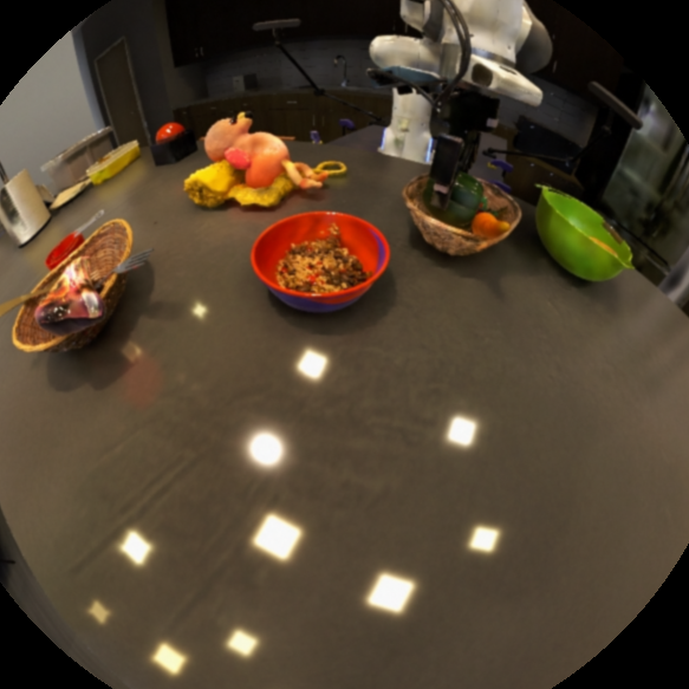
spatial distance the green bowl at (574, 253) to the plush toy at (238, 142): 552 mm
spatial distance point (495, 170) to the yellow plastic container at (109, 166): 1325 mm
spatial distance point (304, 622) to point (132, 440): 211 mm
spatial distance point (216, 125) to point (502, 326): 523 mm
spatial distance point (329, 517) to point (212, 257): 328 mm
